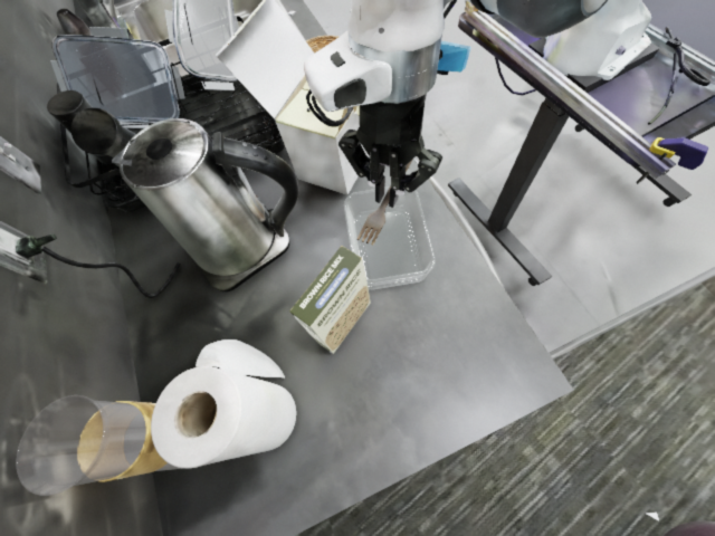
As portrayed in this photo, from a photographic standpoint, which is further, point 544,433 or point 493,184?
point 493,184

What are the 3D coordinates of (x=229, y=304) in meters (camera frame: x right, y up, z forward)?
(-0.223, -0.063, 0.602)

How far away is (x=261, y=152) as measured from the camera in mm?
464

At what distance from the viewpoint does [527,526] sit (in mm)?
1124

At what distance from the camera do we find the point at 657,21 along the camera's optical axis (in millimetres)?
816

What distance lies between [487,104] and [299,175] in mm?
1628

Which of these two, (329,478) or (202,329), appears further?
(202,329)

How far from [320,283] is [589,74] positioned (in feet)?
2.43

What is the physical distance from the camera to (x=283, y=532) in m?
0.46

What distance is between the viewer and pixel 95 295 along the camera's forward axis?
55.8cm

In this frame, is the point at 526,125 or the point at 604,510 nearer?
the point at 604,510

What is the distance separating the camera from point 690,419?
1.21 m

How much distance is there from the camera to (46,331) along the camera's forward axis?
43.7 centimetres

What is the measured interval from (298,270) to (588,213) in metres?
1.51

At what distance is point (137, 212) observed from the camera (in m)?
0.70

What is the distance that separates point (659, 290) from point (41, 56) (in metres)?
2.08

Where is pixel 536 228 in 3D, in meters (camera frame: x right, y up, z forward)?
(0.811, 0.179, 1.558)
